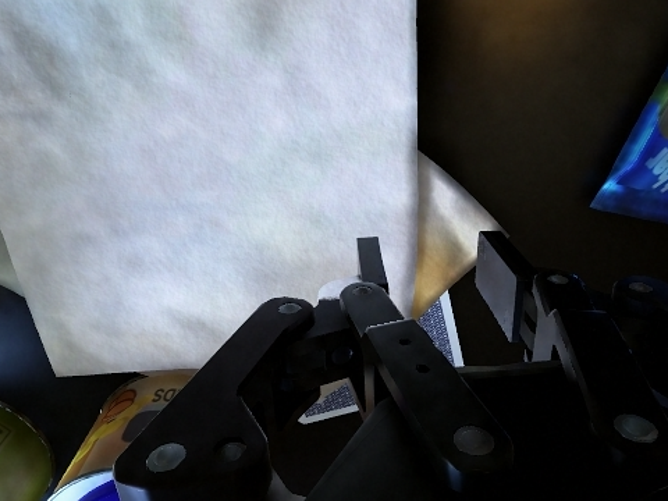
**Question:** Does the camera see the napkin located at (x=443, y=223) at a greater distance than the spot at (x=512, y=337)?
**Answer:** yes

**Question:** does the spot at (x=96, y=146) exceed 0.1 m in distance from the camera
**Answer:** yes

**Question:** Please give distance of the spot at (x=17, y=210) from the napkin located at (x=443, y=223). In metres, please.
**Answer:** around 0.172 m

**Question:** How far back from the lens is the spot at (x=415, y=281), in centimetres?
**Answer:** around 22.2 cm

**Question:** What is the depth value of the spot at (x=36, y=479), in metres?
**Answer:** around 0.249 m

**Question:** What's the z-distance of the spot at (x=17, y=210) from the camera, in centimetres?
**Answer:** around 20.3 cm

